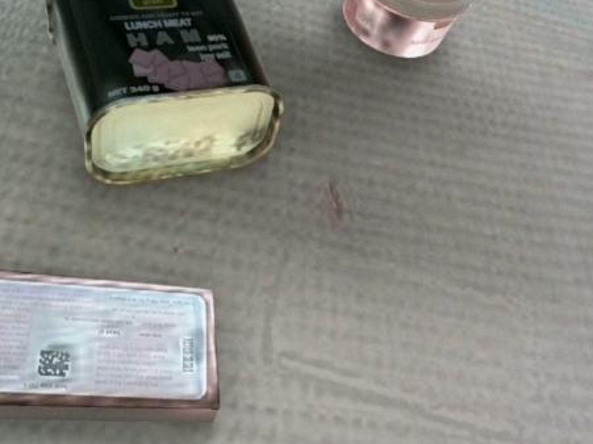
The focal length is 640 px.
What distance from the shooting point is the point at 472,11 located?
18.59 inches

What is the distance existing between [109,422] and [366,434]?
109 millimetres

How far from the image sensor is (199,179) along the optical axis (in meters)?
0.334

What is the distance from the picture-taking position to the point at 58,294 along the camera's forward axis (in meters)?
0.260

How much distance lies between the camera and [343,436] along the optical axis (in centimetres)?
27.8

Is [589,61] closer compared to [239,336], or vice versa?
[239,336]

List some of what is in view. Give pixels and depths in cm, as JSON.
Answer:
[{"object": "round plastic tub", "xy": [368, 15], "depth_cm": 40.1}, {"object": "luncheon meat can", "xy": [141, 82], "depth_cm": 28.2}]

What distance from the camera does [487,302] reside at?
13.13 inches

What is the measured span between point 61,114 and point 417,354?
0.721 ft

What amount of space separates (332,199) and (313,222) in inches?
0.79

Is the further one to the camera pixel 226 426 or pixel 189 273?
pixel 189 273

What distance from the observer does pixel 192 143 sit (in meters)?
0.319

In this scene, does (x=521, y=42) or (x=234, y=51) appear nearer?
(x=234, y=51)

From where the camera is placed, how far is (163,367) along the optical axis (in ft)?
0.833

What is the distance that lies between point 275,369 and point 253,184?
10.2 cm

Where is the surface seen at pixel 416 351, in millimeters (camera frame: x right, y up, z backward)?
(58, -62, -309)

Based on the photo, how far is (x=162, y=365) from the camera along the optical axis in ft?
0.834

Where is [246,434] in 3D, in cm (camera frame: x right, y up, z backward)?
(-2.1, -8.9, -26.9)
